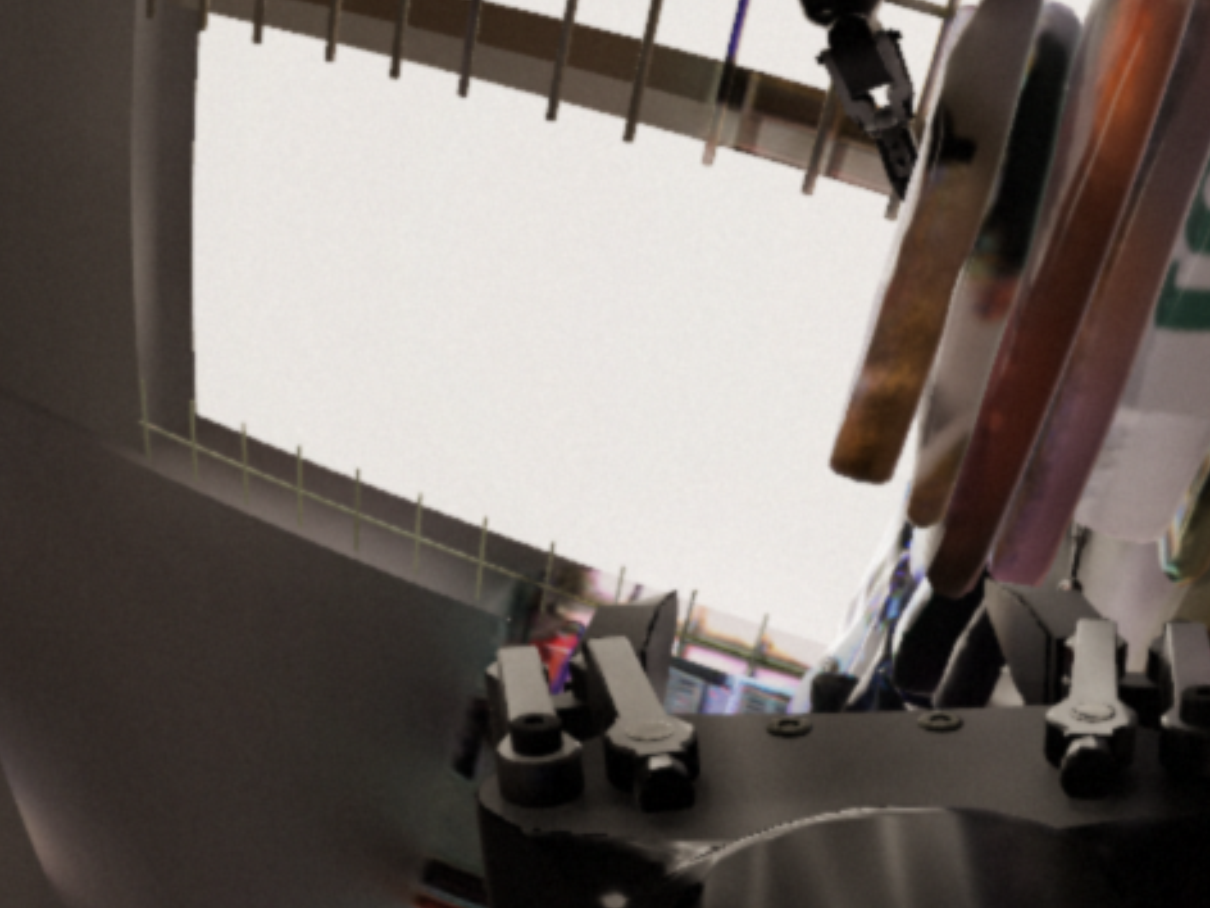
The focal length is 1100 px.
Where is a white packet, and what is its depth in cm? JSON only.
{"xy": [1049, 62], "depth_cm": 42.7}
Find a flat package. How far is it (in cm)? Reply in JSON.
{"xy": [1044, 332], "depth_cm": 42.4}
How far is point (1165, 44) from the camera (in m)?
0.376
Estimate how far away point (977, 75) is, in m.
0.407
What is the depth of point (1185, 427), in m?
0.430
